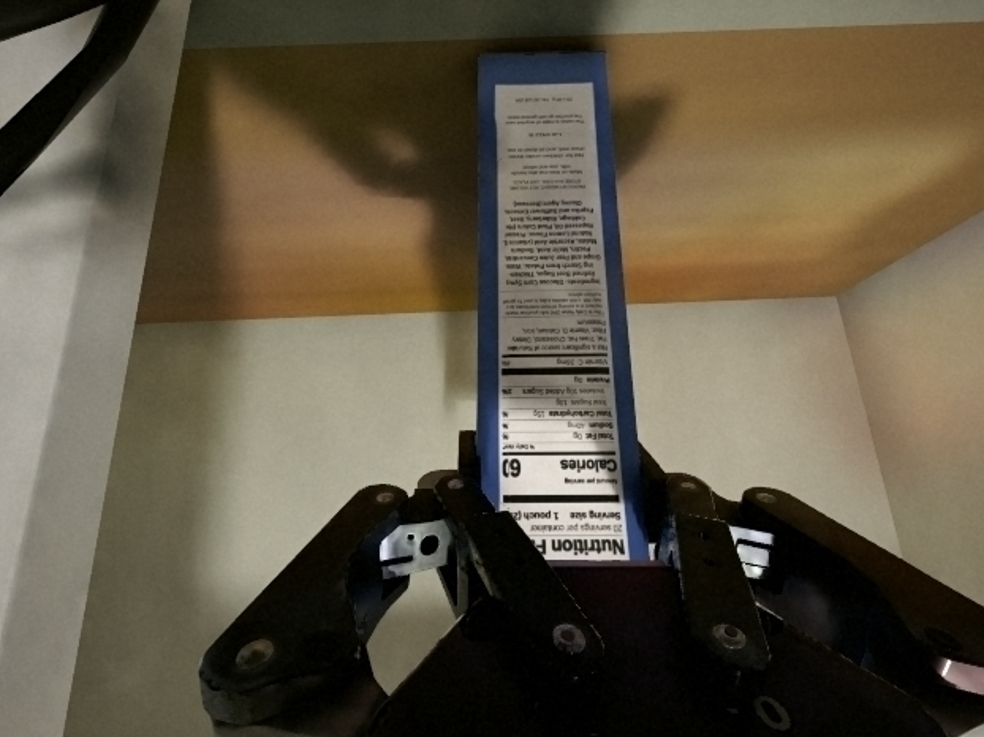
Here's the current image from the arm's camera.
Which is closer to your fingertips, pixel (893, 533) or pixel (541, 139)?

pixel (541, 139)

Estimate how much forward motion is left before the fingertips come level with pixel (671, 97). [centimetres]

8.0 centimetres

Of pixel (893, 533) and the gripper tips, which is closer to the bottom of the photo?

pixel (893, 533)

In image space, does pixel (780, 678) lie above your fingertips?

no

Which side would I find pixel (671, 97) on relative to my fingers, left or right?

right

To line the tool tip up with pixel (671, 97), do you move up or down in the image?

up

